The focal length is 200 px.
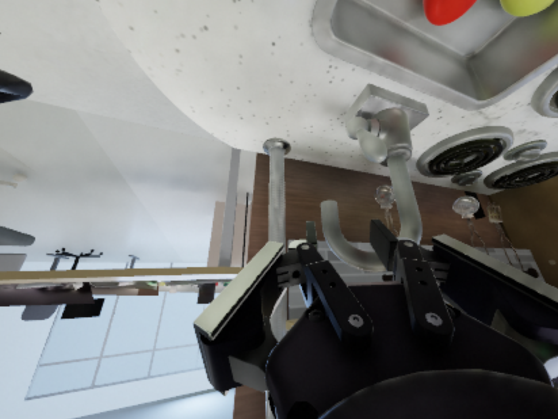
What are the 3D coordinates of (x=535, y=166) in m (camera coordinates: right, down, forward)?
(0.491, -0.085, 0.324)

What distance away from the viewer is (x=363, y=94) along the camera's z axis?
0.212 meters

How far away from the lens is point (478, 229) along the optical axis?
1.372 ft

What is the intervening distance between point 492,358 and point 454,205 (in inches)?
15.80

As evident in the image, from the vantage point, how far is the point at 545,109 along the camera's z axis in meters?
0.207

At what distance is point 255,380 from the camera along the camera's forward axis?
0.073 m

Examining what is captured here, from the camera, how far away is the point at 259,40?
6.88 inches

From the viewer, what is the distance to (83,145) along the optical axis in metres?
1.248

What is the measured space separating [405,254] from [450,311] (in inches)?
1.32

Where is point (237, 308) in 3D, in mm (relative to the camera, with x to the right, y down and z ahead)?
(-15, 37, 82)

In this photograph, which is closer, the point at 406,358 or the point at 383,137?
the point at 406,358

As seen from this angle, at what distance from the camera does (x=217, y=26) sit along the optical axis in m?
0.168

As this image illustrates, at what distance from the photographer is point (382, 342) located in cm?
6.6

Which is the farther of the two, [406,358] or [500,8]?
[500,8]

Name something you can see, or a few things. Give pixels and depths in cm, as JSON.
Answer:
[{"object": "shiny hanging utensil", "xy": [466, 210], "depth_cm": 34.2}, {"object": "tap spout", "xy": [404, 178], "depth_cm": 19.6}, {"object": "red tomato", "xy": [453, 2], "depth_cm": 15.3}, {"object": "tap lever", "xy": [371, 148], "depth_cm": 17.6}]

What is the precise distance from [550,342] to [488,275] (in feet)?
0.084

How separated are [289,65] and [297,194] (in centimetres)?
17.8

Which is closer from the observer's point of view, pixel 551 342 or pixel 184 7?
pixel 551 342
